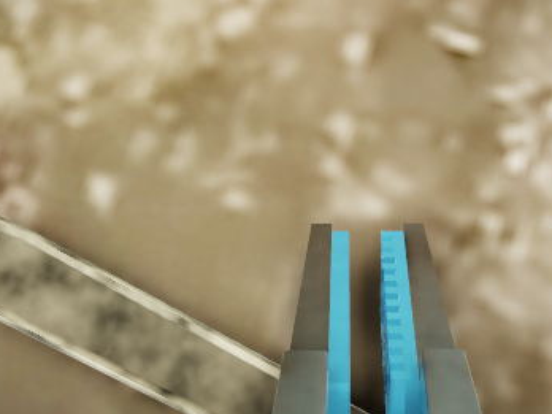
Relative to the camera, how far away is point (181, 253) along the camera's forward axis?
212 mm

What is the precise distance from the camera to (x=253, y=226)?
0.697 feet

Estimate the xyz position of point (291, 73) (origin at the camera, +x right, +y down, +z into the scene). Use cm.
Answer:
(0.3, -2.6, 22.1)

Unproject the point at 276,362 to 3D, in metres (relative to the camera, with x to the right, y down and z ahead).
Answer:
(0.000, 0.029, 0.204)

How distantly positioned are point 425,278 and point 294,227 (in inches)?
1.69

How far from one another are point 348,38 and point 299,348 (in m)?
0.085

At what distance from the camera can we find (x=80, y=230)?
214mm

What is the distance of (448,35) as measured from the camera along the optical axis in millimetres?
221

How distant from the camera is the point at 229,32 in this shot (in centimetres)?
22.5

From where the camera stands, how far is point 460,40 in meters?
0.221

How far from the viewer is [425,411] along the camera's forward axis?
0.137m

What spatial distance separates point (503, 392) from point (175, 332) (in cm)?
6.1

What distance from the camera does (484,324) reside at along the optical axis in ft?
0.668

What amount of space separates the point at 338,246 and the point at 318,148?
0.035 meters

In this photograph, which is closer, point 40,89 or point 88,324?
point 88,324

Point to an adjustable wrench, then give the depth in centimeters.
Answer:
[208,391], 19.8 centimeters
